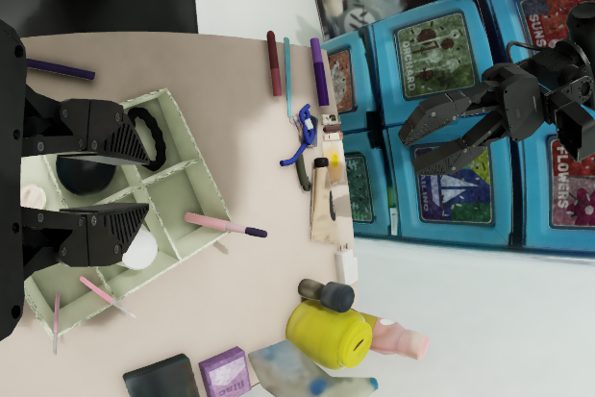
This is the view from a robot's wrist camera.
<question>Up-down offset from the TCP line to the purple cylinder seen at 321,79, per the wrist camera, in cm? Return JSON. Use signs: + is up.</question>
<answer>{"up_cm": 17.6}</answer>
<question>Does the purple small box seen at 229,366 lie left or right of the jaws? Return JSON.</question>
<answer>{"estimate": "right"}</answer>
<question>Tell me the distance between the camera and the purple small box seen at 229,366. I need it in cm. Return JSON.</question>
<answer>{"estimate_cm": 37.8}</answer>
